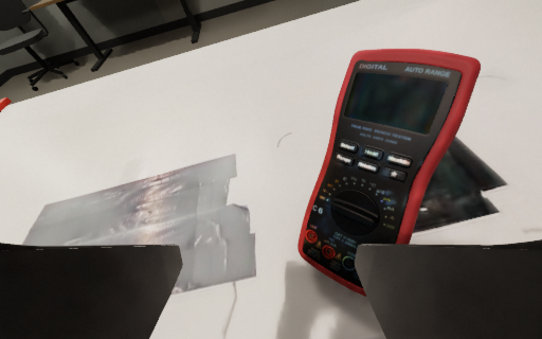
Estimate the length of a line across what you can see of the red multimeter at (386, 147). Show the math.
Actual span ~ 17.5 cm
Endpoints: (339, 283), (421, 48)
Span in the image = sqrt((421 - 339)**2 + (283 - 48)**2) = 249 px
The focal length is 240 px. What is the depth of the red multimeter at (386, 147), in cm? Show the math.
Distance = focal length * actual span / span in the image = 240 * 17.5 / 249 = 16.9 cm
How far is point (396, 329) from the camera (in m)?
0.072
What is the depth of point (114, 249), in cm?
6.1
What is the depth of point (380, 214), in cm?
17.2
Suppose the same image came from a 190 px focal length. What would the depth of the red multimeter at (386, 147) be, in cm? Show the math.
Distance = focal length * actual span / span in the image = 190 * 17.5 / 249 = 13.4 cm
